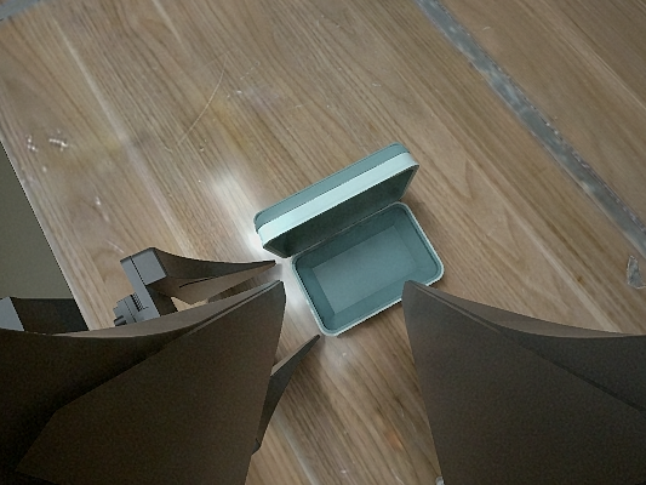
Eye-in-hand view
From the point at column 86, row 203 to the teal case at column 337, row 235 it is 26 centimetres.
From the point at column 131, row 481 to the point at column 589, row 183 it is 37 centimetres.
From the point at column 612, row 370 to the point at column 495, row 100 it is 34 centimetres.
